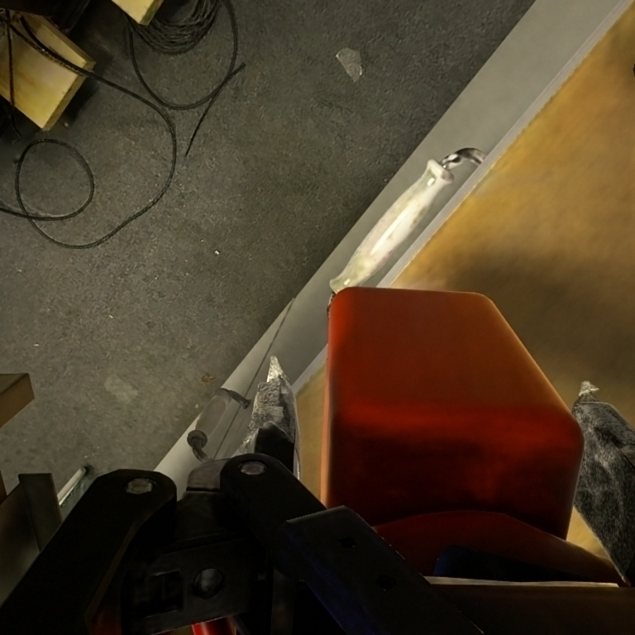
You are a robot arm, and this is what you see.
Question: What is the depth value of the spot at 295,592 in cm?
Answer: 9.4

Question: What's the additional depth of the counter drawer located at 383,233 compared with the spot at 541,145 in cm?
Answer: 10.1

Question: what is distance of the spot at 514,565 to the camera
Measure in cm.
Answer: 12.5

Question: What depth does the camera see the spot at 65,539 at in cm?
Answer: 9.6

